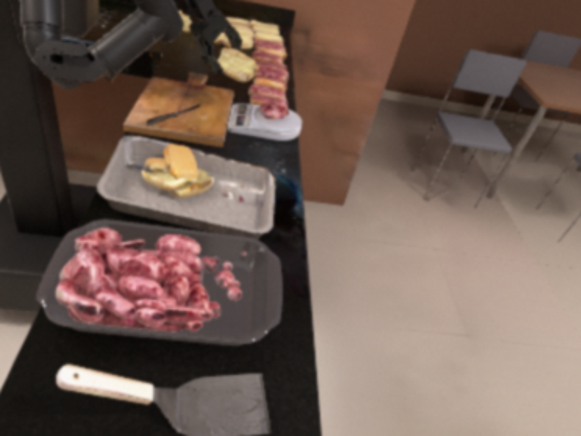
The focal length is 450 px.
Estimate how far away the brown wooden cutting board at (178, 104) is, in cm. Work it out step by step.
Actual span: about 27.7 cm
Opposite edges: (139, 98), (229, 113)
Span in the image = sqrt((229 - 139)^2 + (113 - 98)^2) = 91 px
Distance from the camera = focal length * actual span / span in the image = 450 * 27.7 / 91 = 137.0 cm
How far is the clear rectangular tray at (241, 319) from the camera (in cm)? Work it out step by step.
Actual span: about 43.0 cm
Opposite edges: (46, 270), (282, 296)
Span in the image = sqrt((282 - 46)^2 + (296 - 270)^2) = 237 px
Distance from the camera = focal length * actual span / span in the image = 450 * 43.0 / 237 = 81.6 cm
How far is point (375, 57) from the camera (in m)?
2.233
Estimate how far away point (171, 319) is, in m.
0.795
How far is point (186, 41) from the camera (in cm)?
183.0
